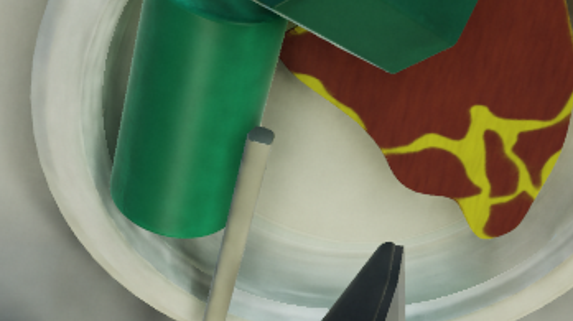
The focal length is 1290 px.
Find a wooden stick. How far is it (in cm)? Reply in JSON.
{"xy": [251, 168], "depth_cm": 28.4}
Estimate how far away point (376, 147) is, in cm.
31.9
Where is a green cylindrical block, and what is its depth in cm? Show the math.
Location: (183, 63)
Edges: (128, 78), (266, 103)
Apparent span = √((266 - 128)² + (103 - 78)²) = 140 px
Physical span ≈ 2.9 cm
Distance from the camera = focal length · physical span / apparent span = 1290 · 2.9 / 140 = 26.7 cm
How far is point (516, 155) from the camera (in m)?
0.312
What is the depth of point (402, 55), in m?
0.261
